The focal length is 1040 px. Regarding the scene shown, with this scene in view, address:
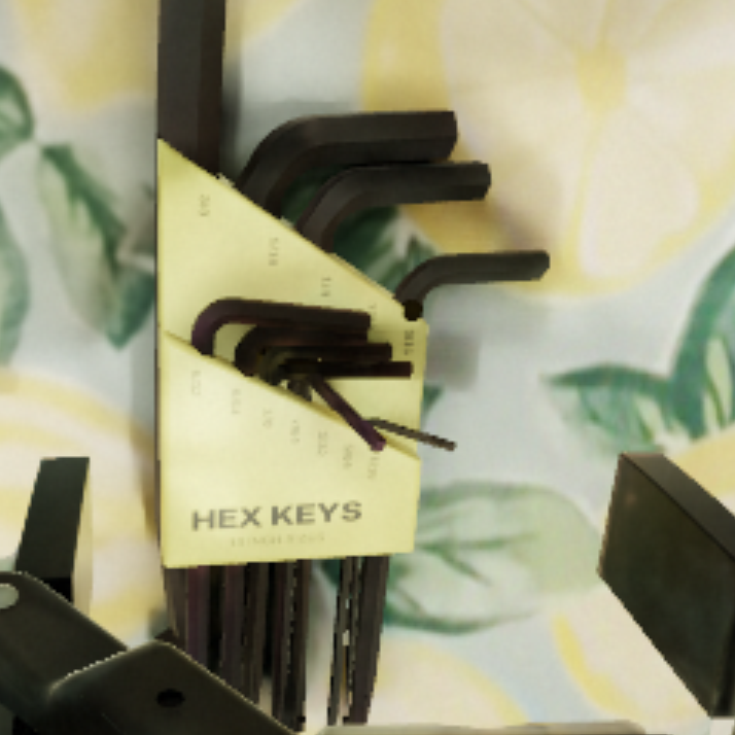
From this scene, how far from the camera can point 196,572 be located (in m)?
0.191

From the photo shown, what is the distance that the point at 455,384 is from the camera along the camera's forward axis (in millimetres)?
210

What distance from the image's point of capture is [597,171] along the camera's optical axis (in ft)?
0.666

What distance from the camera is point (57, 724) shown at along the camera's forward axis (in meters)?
0.089

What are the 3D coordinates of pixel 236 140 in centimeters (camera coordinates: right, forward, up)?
(-2.4, 18.7, 4.0)

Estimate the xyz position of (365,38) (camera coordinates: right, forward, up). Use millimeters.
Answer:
(-1, 187, 56)

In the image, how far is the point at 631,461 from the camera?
6.36 inches

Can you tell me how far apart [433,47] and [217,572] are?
109 millimetres

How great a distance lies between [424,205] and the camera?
0.198 meters

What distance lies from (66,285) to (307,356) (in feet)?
0.154

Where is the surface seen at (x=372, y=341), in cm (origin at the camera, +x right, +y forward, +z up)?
(0.0, 19.0, 0.4)

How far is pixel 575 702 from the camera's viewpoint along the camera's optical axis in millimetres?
241

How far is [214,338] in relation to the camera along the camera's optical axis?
177 mm

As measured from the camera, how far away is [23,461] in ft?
0.643
